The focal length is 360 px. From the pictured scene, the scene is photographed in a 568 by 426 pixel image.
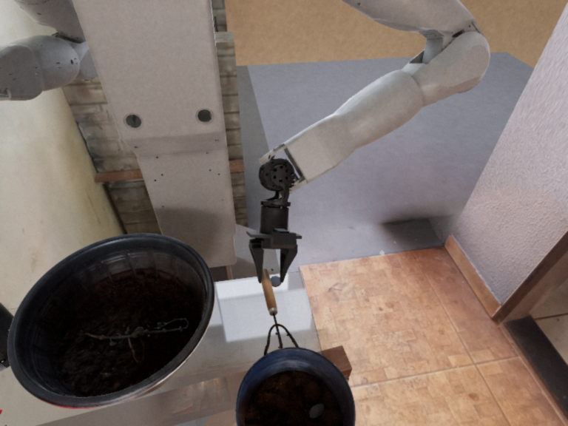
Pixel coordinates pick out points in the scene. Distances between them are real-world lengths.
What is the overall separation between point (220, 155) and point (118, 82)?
0.25 metres

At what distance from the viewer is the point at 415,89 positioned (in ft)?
2.23

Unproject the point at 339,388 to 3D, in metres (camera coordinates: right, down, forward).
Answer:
(0.083, 0.266, 0.539)

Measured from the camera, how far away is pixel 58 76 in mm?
736

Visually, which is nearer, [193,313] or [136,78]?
[136,78]

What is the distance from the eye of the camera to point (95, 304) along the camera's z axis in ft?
2.30

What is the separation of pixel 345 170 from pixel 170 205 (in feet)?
5.86

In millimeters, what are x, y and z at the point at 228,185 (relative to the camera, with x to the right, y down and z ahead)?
(-127, -63, 814)

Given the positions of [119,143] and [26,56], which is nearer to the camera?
[26,56]

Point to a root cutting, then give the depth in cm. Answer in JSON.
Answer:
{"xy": [142, 332], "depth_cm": 65.4}

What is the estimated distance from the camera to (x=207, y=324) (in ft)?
1.89

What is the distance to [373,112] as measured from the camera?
67.6 centimetres

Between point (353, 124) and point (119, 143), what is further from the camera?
point (119, 143)

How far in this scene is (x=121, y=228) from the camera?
1.69 m

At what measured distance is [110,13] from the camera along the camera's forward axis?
1.624ft

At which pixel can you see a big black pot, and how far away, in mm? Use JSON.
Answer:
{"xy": [66, 356], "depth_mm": 626}

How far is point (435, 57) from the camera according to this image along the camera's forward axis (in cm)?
67.9

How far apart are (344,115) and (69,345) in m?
0.66

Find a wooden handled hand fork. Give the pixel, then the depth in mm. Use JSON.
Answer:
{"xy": [272, 310], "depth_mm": 730}

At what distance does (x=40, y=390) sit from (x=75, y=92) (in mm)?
1058

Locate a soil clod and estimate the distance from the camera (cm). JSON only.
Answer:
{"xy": [267, 405], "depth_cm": 53.2}
